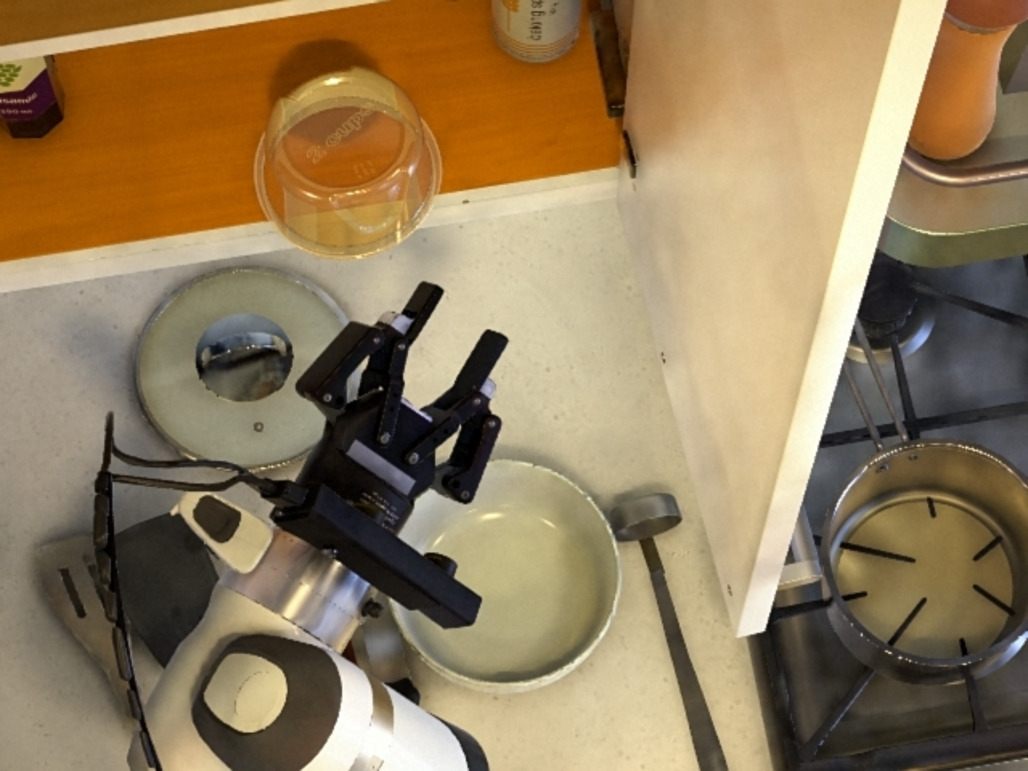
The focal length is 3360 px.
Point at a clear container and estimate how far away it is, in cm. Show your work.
Position in the image: (347, 163)
Opposite edges: (295, 87), (393, 247)
Span in the image = √((393 - 295)² + (247 - 87)²) = 188 px
Real span ≈ 11.7 cm
Depth = focal length × real span / span in the image = 3360 × 11.7 / 188 = 209.1 cm
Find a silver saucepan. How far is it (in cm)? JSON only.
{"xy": [897, 508], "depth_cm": 258.5}
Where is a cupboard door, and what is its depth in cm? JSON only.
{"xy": [736, 212], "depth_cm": 171.3}
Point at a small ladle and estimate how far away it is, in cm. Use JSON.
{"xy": [646, 522], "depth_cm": 262.5}
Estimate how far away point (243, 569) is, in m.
2.038
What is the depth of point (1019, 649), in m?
2.629
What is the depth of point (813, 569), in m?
2.052
